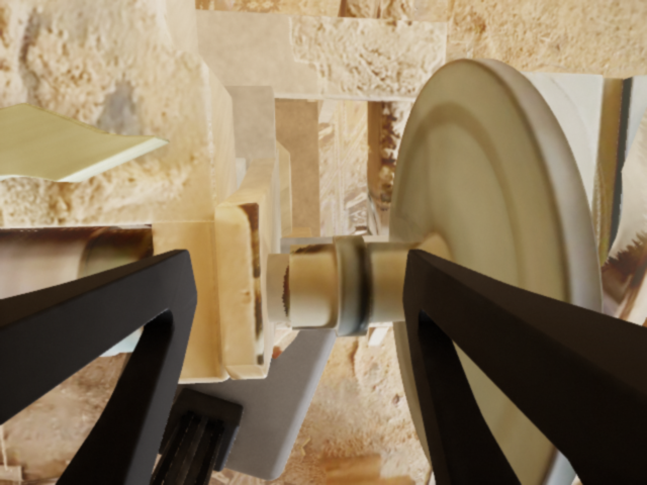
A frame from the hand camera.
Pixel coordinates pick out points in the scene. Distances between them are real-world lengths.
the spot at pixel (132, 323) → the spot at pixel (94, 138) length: 0.146 meters
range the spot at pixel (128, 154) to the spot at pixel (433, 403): 0.173 meters
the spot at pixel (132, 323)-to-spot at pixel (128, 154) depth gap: 0.121 meters
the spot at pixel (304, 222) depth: 0.575 meters
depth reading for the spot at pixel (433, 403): 0.071 meters
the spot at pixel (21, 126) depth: 0.174 meters
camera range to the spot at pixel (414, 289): 0.082 meters
